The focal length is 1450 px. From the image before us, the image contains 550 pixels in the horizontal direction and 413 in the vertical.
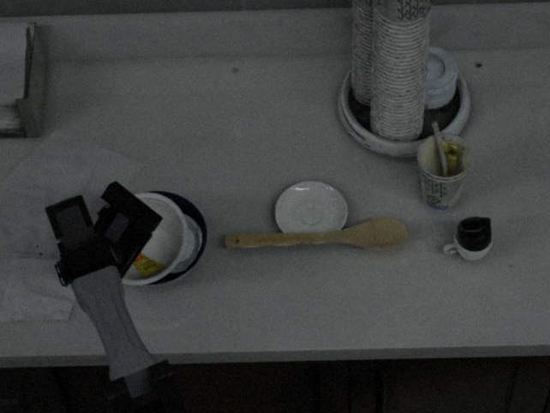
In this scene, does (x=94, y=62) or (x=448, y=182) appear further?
(x=94, y=62)

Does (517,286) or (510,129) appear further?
(510,129)

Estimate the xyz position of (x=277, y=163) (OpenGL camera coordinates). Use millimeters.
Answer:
(4, 74, -2493)

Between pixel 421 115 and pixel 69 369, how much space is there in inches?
28.48

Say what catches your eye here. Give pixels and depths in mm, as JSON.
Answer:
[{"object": "paper cup", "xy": [448, 189], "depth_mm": 2356}, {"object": "wooden spoon", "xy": [364, 237], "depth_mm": 2377}]

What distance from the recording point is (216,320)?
7.666 feet

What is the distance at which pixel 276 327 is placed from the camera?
7.628 ft

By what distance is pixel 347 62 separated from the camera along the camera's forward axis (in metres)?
2.603

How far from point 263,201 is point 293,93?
231mm

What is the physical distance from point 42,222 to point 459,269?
0.701 metres

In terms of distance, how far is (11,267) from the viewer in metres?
2.404

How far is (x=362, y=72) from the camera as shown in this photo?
8.082 feet

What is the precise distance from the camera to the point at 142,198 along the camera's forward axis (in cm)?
234.1

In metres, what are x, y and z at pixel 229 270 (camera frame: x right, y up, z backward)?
(-0.075, -0.105, -2.385)

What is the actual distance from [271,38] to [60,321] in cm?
63.4

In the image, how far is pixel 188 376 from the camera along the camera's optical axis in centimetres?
244.6

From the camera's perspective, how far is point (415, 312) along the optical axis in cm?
232.9
